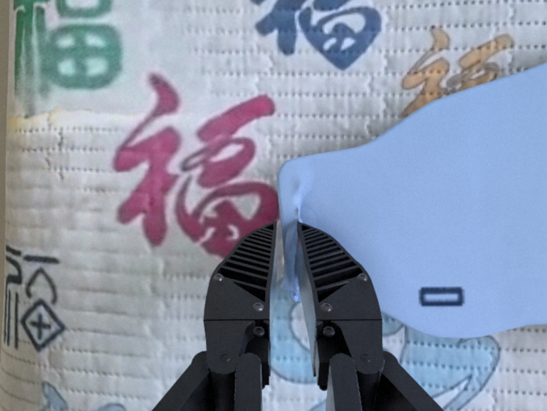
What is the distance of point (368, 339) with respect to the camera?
0.388 ft

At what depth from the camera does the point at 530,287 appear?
0.615 ft

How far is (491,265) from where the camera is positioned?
0.188 metres

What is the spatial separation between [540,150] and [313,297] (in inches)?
5.46

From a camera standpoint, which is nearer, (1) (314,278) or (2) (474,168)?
(1) (314,278)

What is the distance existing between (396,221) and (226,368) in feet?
0.376

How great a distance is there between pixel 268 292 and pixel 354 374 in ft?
0.137

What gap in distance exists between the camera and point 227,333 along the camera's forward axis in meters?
0.120

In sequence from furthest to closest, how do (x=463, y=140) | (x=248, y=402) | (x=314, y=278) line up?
(x=463, y=140) → (x=314, y=278) → (x=248, y=402)

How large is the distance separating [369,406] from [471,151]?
12.9 cm

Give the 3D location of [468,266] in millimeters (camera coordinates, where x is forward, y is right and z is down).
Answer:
(188, 97, 30)

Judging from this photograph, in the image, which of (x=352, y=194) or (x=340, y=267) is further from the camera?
(x=352, y=194)

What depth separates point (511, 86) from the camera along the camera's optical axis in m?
0.182

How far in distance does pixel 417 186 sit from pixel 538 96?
71mm

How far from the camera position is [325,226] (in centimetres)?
19.1

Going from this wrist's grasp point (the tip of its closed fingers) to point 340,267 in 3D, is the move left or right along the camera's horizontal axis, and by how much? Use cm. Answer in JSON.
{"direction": "right", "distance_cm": 2.0}

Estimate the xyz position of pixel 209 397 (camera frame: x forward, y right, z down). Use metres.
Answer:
(0.115, -0.019, 0.058)

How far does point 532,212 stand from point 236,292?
15.1 cm

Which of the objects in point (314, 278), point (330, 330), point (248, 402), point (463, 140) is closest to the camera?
point (248, 402)

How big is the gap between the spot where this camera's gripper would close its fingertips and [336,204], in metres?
0.032

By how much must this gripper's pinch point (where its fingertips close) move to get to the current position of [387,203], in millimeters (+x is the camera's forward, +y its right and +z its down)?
(3, 50, -21)

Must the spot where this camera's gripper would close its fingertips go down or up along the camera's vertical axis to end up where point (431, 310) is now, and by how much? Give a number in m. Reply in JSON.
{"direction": "down", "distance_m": 0.033}

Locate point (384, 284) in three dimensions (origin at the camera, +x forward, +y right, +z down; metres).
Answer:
(0.190, 0.056, 0.039)

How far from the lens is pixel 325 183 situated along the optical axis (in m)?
0.187

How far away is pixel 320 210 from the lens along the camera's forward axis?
0.190m

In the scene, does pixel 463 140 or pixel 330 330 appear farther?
pixel 463 140

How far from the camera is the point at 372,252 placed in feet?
0.621
